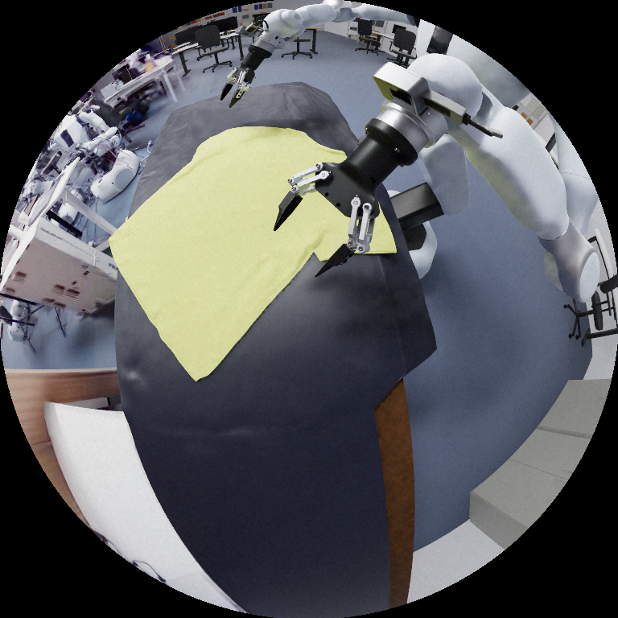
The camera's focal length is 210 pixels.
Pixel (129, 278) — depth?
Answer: 14 inches
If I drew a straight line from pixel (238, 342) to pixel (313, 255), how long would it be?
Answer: 8 inches
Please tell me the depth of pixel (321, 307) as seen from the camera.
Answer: 14 inches
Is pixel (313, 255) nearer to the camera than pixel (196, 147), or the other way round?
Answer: Pixel (313, 255)
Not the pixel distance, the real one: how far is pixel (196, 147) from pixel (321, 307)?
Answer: 24 inches
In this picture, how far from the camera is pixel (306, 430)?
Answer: 13 inches
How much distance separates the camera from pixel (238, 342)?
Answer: 14 inches
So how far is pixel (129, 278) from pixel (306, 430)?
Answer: 19 inches
